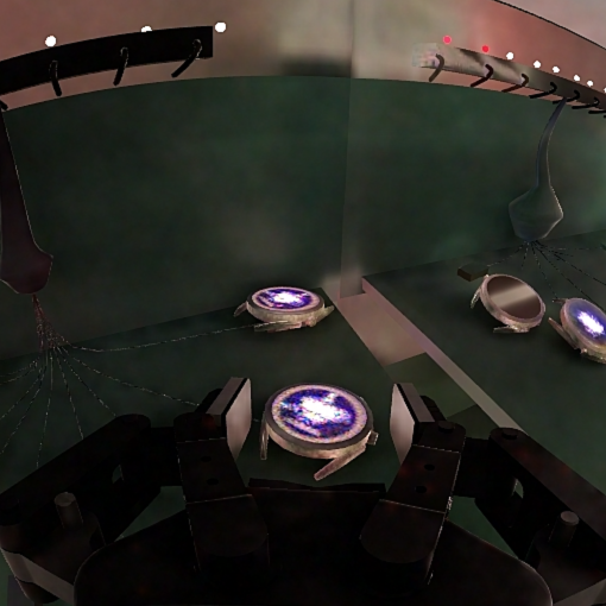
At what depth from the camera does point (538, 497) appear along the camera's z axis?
0.239 ft

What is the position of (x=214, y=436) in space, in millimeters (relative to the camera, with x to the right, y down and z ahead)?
(-24, 36, 100)

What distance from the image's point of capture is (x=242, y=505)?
61 millimetres

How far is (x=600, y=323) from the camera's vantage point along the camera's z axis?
0.202m

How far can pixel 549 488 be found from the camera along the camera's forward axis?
2.76 inches

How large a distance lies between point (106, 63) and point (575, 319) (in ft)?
0.950

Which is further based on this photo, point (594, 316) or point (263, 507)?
point (594, 316)

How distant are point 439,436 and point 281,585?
2.53 inches

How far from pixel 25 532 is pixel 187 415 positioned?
2.31 inches

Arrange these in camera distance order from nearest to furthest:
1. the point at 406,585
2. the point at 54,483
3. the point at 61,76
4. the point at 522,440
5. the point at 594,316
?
the point at 406,585 < the point at 54,483 < the point at 522,440 < the point at 61,76 < the point at 594,316

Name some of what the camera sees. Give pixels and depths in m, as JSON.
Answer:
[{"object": "watch", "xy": [327, 429], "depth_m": 0.150}]

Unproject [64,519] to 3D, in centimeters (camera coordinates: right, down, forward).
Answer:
(-5.1, 4.5, 6.4)

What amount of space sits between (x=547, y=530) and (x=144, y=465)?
0.346 feet

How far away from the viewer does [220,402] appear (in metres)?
0.125

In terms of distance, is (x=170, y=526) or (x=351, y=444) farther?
(x=351, y=444)

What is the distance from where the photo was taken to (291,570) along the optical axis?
55 mm

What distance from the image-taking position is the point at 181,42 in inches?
5.84

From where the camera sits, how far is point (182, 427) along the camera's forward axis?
0.104 meters
